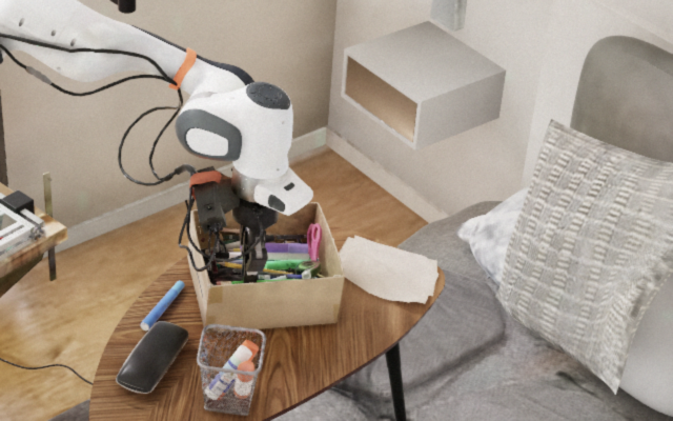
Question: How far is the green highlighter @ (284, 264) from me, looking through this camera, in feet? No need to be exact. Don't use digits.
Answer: Eight feet

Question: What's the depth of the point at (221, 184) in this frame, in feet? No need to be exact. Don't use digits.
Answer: Seven feet

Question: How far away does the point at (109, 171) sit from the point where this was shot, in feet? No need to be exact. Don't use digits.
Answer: Thirteen feet

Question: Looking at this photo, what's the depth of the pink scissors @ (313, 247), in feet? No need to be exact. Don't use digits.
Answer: Eight feet

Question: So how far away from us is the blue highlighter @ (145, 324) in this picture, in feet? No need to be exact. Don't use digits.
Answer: Eight feet

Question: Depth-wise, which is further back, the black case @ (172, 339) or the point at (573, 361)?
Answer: The point at (573, 361)

